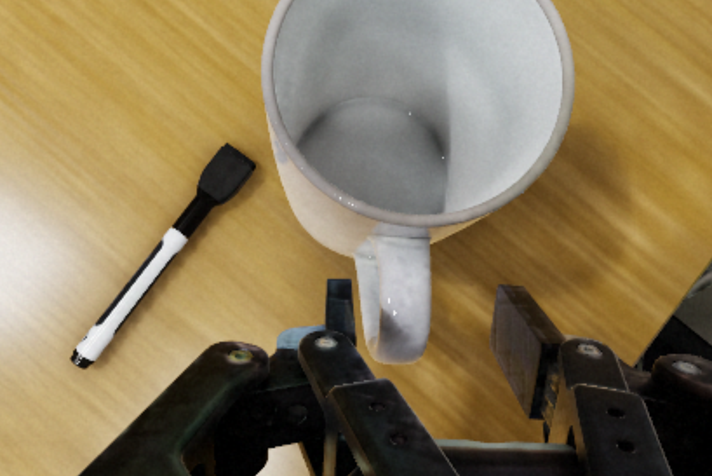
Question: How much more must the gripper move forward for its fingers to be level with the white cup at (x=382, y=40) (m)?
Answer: 0.086 meters

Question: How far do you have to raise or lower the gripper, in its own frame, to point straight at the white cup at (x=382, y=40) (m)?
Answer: up by 0.075 meters

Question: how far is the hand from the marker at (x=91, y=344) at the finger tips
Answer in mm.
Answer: 159 millimeters

